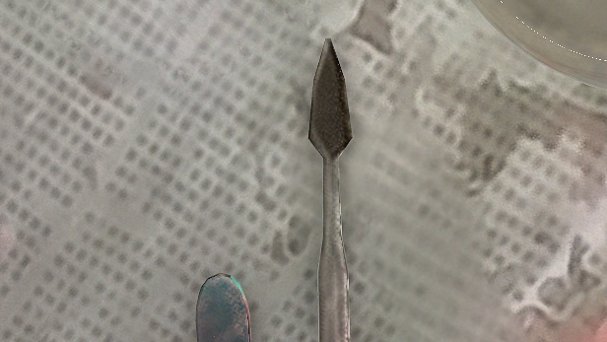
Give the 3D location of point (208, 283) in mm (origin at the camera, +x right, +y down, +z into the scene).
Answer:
(-21, 25, 115)

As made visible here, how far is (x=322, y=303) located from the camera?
0.112 metres

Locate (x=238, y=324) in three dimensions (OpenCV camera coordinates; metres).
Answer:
(-0.014, 0.034, 0.114)

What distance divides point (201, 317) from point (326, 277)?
0.095 feet

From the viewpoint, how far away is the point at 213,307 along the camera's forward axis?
11.5 centimetres

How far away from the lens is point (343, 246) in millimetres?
113

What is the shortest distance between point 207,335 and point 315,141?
4.9 cm

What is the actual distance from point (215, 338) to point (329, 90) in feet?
0.196

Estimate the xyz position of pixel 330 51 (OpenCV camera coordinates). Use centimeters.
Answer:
(0.6, -2.6, 11.3)

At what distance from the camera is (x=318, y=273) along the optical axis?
0.371 ft

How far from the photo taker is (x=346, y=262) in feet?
0.371

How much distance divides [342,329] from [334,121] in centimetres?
4.5

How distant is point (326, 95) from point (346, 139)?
1.1cm

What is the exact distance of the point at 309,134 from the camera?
0.373ft

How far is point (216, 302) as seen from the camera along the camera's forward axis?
115 millimetres

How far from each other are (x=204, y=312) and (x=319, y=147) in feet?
0.145

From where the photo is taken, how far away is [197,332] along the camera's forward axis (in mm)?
115

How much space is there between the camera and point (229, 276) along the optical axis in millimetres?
115
